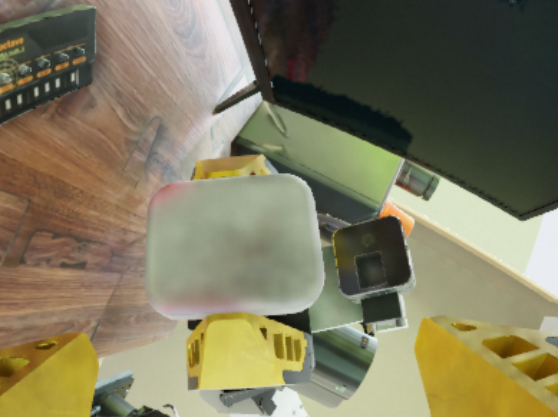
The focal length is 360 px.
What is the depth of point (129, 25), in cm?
27.0
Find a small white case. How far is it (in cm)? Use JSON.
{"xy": [248, 237], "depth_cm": 12.6}
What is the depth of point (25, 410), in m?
0.060
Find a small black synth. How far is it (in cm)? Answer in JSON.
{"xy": [48, 62], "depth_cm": 19.4}
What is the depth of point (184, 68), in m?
0.379
